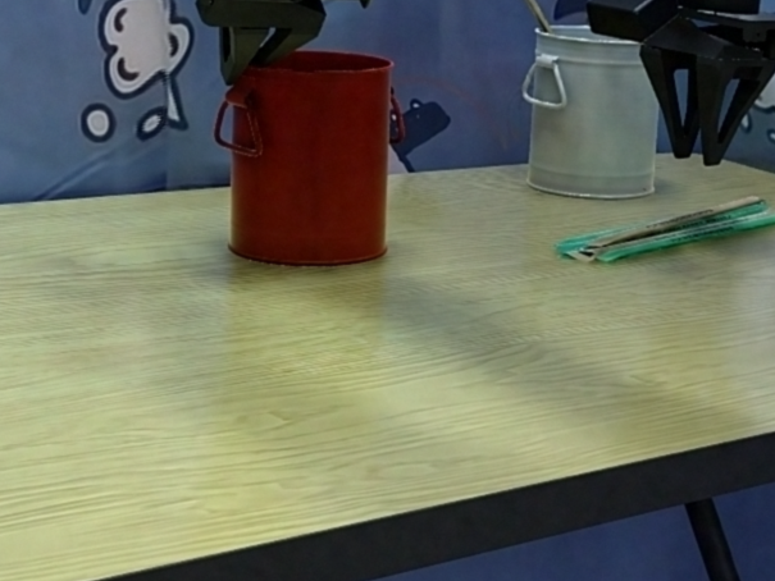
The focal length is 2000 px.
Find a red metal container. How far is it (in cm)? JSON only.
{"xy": [304, 114], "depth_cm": 115.5}
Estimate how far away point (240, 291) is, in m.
1.106
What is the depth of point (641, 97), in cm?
144.8
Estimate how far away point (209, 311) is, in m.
1.057
